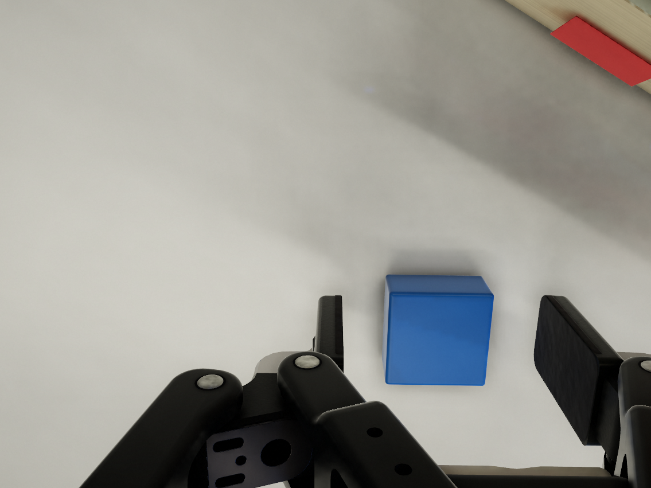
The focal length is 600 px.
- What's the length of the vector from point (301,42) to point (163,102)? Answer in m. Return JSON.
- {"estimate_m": 0.041}
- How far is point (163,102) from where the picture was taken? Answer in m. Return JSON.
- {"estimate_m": 0.165}
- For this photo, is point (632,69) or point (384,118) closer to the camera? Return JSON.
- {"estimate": "point (632,69)"}
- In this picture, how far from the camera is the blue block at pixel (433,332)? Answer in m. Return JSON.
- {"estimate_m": 0.168}
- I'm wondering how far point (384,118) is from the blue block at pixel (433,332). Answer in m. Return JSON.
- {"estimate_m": 0.061}
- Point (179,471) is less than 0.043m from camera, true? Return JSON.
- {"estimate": false}
